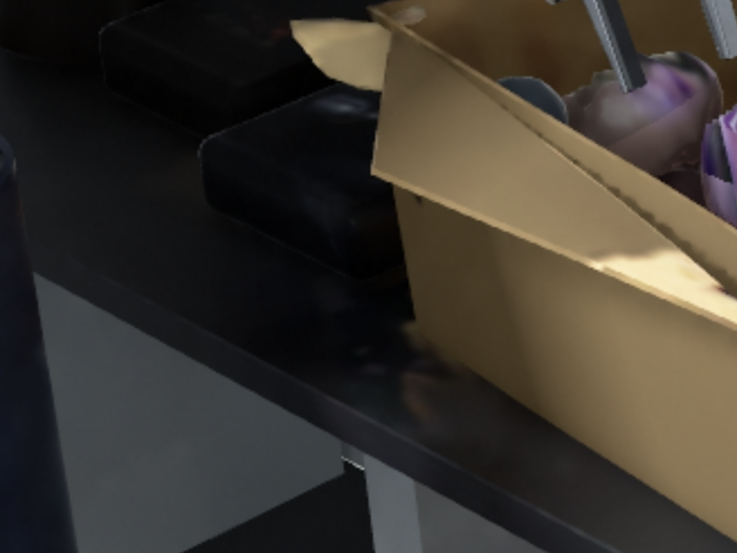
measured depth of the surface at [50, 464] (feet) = 8
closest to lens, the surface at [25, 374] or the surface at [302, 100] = surface at [25, 374]
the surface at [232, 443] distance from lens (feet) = 12
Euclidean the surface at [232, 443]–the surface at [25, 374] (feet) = 3
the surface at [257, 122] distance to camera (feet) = 9
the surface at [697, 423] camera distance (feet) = 8
